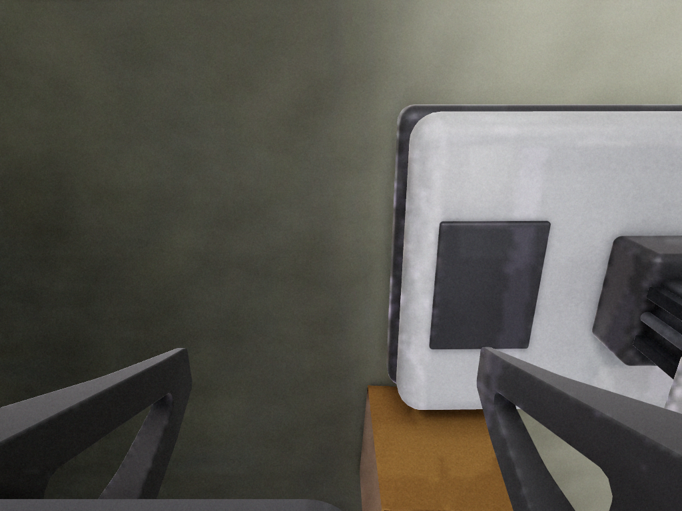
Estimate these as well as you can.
Q1. Euclidean distance, fingertips → point (669, 402)?
a) 741 mm b) 348 mm
A1. b) 348 mm

Q2. how far do I still have to push forward to be even with point (677, 386)
a) 258 mm b) 408 mm c) 163 mm d) 644 mm
A2. c) 163 mm

Q3. How far left/right must the TCP travel to sit in line with point (677, 386)?
a) 264 mm right b) 264 mm left
A3. a) 264 mm right

Q4. Looking through the wrist camera, do I go up or down to face point (677, 386) head-on?
a) up b) down
A4. b) down

